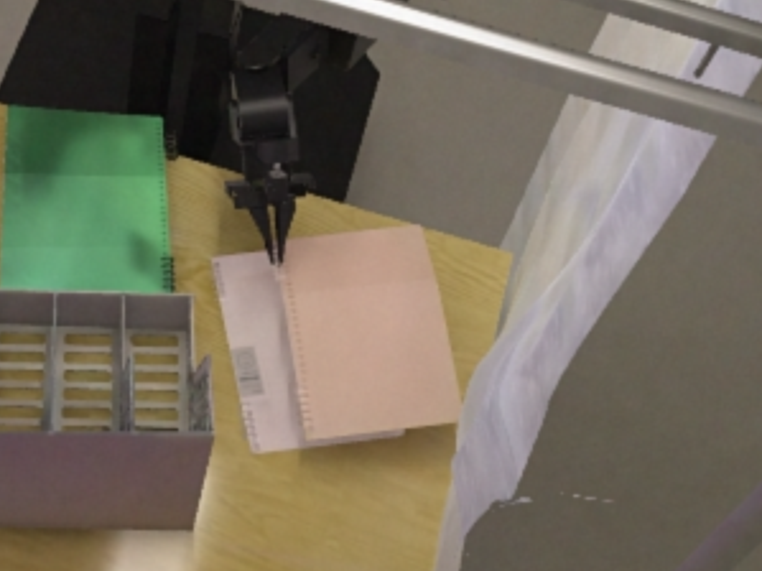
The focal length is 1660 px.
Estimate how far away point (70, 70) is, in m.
2.809
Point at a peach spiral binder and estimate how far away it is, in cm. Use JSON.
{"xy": [342, 319], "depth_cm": 193.3}
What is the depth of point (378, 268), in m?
1.972
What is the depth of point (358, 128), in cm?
278.6
